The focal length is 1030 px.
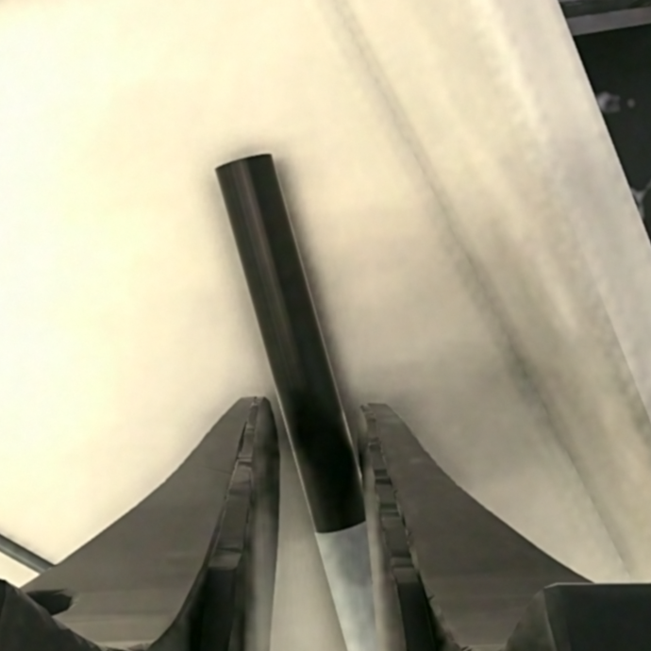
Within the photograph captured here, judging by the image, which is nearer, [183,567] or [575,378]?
[183,567]

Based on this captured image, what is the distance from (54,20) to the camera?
15.4 centimetres

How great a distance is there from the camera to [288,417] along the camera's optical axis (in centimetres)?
15.4

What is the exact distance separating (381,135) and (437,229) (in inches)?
0.69

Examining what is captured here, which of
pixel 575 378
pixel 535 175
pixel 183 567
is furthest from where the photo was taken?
pixel 575 378

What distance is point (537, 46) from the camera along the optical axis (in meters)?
0.126

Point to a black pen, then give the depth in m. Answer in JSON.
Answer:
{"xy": [254, 231], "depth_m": 0.151}

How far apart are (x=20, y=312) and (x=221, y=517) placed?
6.7 cm

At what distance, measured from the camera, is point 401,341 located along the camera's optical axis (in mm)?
164

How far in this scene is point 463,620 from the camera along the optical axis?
7.2 cm

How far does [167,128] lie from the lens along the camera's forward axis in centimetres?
15.7

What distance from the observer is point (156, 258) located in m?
0.156

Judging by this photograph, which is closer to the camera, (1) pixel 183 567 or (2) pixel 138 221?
(1) pixel 183 567

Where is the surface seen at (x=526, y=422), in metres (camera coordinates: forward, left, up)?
(0.168, -0.033, -0.016)

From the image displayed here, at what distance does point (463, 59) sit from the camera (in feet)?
0.439

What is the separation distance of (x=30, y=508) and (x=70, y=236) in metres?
0.040

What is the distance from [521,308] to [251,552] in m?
0.067

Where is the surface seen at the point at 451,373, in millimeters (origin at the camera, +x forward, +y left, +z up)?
(165, -20, -8)
